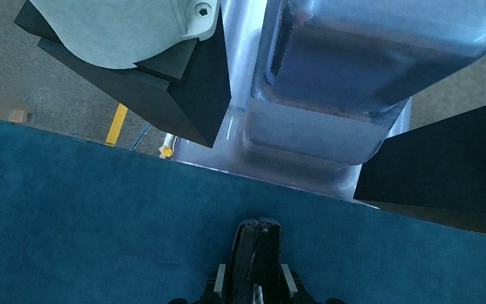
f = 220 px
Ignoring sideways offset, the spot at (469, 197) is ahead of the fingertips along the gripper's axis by 9.0 cm.
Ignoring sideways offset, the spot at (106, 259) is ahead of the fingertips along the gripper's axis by 1.5 cm.
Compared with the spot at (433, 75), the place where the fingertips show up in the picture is lower.
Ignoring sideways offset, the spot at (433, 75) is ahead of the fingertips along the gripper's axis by 6.7 cm.
